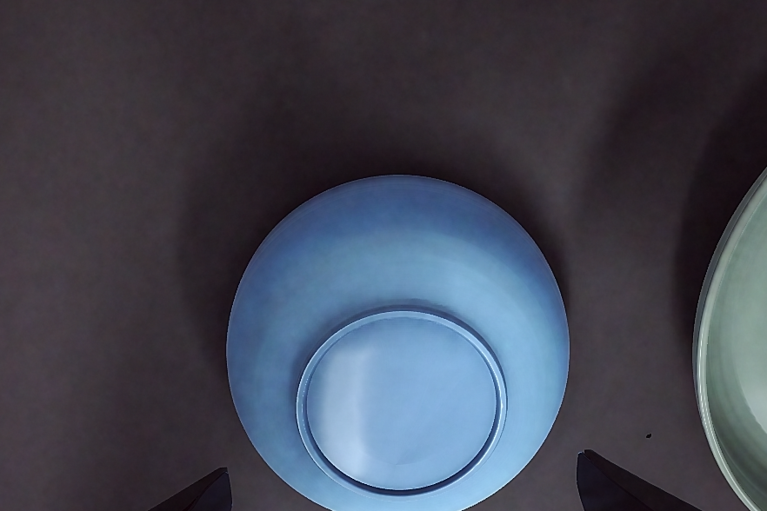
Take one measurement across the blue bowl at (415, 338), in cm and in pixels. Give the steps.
Physical size ≈ 11.3 cm
Edges: (226, 348), (569, 348)
Apparent size = 569 − 226 = 343 px
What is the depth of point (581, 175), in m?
0.20
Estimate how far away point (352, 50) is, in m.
0.18
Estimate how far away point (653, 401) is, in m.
0.23
